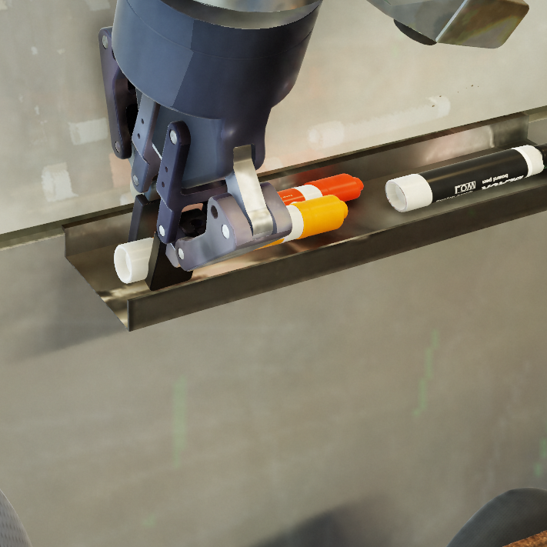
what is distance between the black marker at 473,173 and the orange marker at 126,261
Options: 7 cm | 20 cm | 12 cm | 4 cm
20 cm

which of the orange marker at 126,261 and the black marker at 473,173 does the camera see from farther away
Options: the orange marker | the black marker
the black marker

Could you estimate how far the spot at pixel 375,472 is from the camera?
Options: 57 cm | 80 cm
80 cm

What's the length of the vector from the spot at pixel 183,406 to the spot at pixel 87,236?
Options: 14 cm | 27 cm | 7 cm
14 cm

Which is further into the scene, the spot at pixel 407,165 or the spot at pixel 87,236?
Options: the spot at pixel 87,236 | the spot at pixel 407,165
the spot at pixel 407,165

